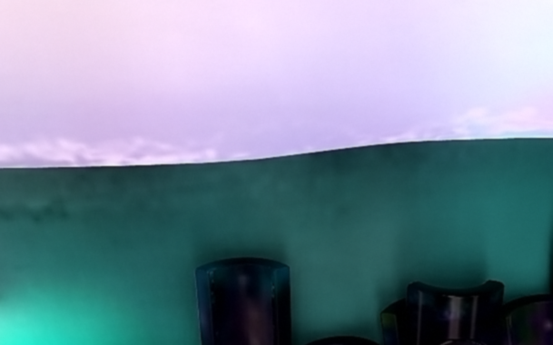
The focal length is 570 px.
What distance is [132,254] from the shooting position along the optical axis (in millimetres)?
139

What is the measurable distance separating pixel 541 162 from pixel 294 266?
0.063 meters

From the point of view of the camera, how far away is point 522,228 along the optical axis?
0.135m

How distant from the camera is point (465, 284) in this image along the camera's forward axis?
13.9 centimetres

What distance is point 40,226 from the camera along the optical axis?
138mm

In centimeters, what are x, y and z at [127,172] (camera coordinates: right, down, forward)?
(-3.5, 0.1, 13.4)

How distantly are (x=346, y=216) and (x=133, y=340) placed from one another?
0.064m

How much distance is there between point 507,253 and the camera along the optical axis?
13.7 cm

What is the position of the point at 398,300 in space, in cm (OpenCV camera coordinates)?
(3.1, 3.3, 14.1)

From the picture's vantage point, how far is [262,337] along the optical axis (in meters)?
0.137

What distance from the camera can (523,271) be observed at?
0.452 ft

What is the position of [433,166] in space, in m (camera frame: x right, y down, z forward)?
(0.037, -0.001, 0.132)

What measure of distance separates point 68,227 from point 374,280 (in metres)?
0.076

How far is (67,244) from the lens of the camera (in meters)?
0.139

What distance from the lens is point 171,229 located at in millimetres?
137
